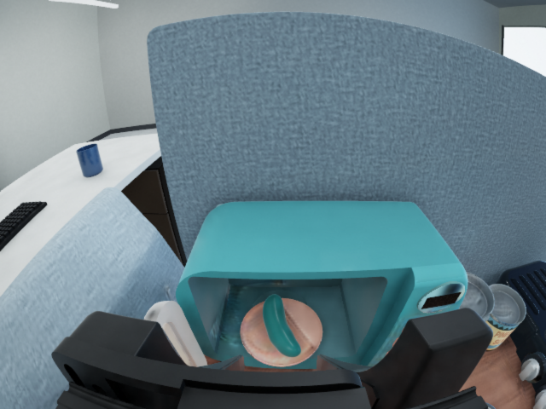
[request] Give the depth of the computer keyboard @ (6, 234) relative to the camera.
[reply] approx. 38.9 cm
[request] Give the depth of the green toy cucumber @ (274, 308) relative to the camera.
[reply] approx. 23.3 cm
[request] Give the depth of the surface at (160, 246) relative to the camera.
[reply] approx. 34.3 cm
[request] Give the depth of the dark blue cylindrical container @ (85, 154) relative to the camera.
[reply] approx. 66.1 cm
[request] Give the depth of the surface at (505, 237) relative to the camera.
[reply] approx. 25.5 cm
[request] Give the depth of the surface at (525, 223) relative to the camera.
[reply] approx. 24.3 cm
